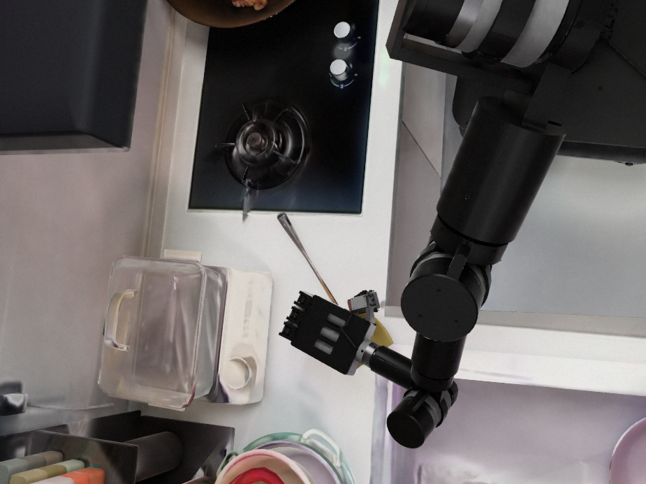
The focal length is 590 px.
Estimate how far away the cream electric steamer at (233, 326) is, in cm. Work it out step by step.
Physical size: about 28.4 cm
Edges: (228, 404), (238, 269)
Size in the image = sqrt((238 - 228)^2 + (404 - 269)^2) = 135 px
Distance = focal length * physical size / size in the image = 590 * 28.4 / 135 = 124.1 cm
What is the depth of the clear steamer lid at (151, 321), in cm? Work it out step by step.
Physical size: about 27.7 cm
Edges: (143, 400), (158, 259)
Size in the image = sqrt((158 - 143)^2 + (400 - 259)^2) = 142 px
Distance = focal length * physical size / size in the image = 590 * 27.7 / 142 = 115.1 cm
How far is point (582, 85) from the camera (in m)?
1.586
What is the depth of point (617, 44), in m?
1.575
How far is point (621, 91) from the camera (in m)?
1.555
